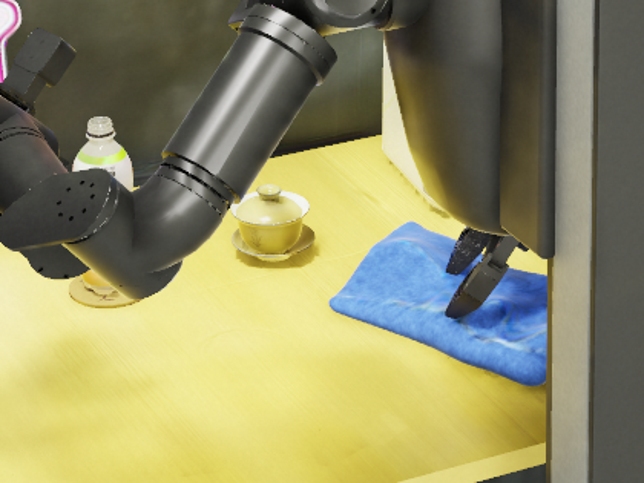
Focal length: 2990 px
Prompt: Please tell me the depth of the teacup lid at pixel x=270, y=203 as seen from the camera.
Response: Around 348 cm

Prompt: How broad is the teacup lid at pixel x=270, y=203?
Response: Around 6 cm

